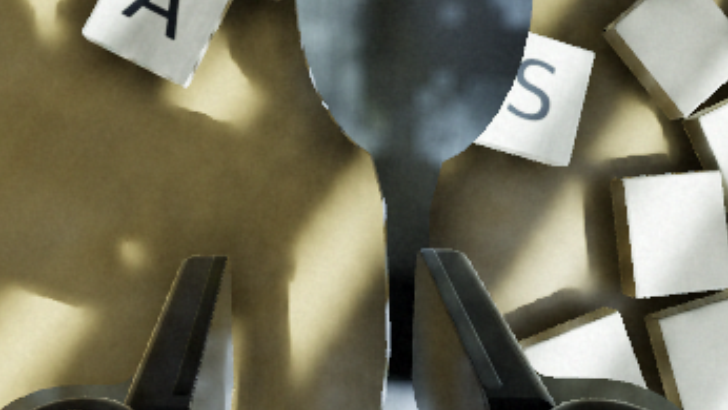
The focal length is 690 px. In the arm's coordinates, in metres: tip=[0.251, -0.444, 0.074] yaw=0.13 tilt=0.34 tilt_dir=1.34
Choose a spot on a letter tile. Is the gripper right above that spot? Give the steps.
Letter tile: pixel (668, 240)
Where the gripper would land: (306, 298)
Gap right in the image ≈ 0.060 m
Gap up in the image ≈ 0.009 m
Image right, in the arm's axes = (cos(yaw), sin(yaw)) = (cos(0.13), sin(0.13)) = (0.992, 0.130)
Image up, in the arm's axes = (-sin(yaw), cos(yaw)) = (-0.130, 0.992)
Move = gap right × image right + gap up × image up = 0.060 × (0.992, 0.130) + 0.009 × (-0.130, 0.992) = (0.058, 0.017) m
Target = tip + move = (0.251, -0.444) + (0.058, 0.017) = (0.309, -0.427) m
Length of the move = √(0.058² + 0.017²) = 0.060 m
Lined up (within 0.02 m)? 0.060 ≥ 0.02, so no
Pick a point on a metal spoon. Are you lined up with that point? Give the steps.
Metal spoon: pixel (436, 3)
Where the gripper would land: (306, 298)
Gap right in the image ≈ 0.021 m
Gap up in the image ≈ 0.049 m
Image right, in the arm's axes = (cos(yaw), sin(yaw)) = (cos(0.13), sin(0.13)) = (0.992, 0.130)
Image up, in the arm's axes = (-sin(yaw), cos(yaw)) = (-0.130, 0.992)
Move = gap right × image right + gap up × image up = 0.021 × (0.992, 0.130) + 0.049 × (-0.130, 0.992) = (0.014, 0.051) m
Target = tip + move = (0.251, -0.444) + (0.014, 0.051) = (0.265, -0.393) m
Length of the move = √(0.014² + 0.051²) = 0.053 m
Lined up (within 0.02 m)? 0.053 ≥ 0.02, so no
